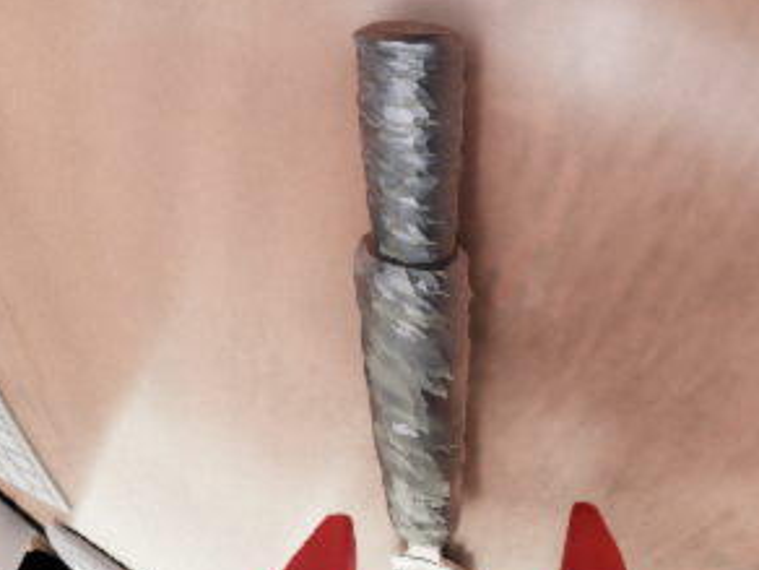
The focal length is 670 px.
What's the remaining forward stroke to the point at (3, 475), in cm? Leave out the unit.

13.4

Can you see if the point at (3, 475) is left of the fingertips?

Yes

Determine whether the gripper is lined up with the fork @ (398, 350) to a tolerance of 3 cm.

No

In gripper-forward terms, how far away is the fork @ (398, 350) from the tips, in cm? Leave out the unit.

0.5

